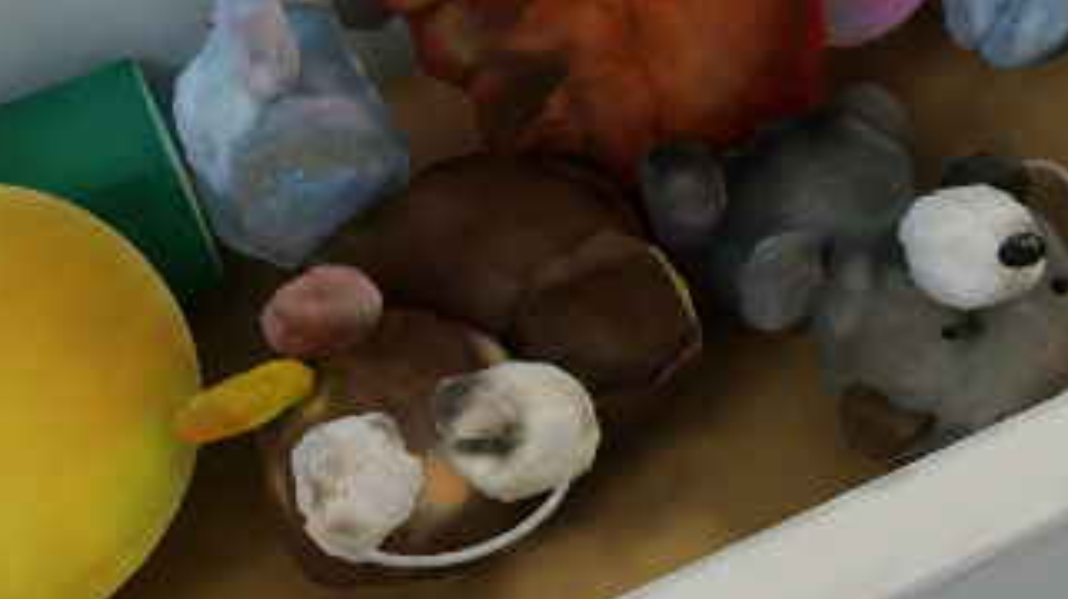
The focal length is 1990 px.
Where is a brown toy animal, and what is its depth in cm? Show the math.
Location: (460, 394)
Opposite edges: (277, 518), (628, 208)
Apparent size = √((628 - 277)² + (518 - 208)²) = 468 px
True size ≈ 6.7 cm
Depth = focal length × true size / apparent size = 1990 × 6.7 / 468 = 28.5 cm
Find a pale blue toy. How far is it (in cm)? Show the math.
Location: (297, 128)
Opposite edges: (186, 162), (365, 75)
Apparent size = √((365 - 186)² + (162 - 75)²) = 199 px
True size ≈ 3.0 cm
Depth = focal length × true size / apparent size = 1990 × 3.0 / 199 = 30.0 cm
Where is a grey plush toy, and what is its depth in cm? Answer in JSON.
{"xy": [856, 254], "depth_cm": 28.0}
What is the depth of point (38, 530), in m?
0.25
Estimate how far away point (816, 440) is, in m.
0.30
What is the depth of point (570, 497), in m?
0.29
